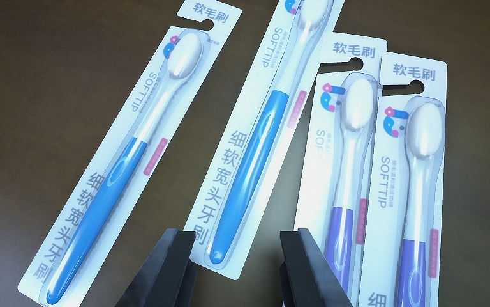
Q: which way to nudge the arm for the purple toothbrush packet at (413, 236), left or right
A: right
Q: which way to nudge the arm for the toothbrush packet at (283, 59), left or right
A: right
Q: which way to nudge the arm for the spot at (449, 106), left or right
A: right
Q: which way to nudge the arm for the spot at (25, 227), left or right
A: left
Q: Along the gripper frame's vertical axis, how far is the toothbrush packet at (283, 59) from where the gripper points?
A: up: 3.3 inches
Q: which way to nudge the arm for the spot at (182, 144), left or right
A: left
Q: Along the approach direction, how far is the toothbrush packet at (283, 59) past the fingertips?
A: 3.3 inches
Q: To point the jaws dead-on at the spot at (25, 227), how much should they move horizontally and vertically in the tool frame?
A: left: 5.4 inches, down: 0.8 inches
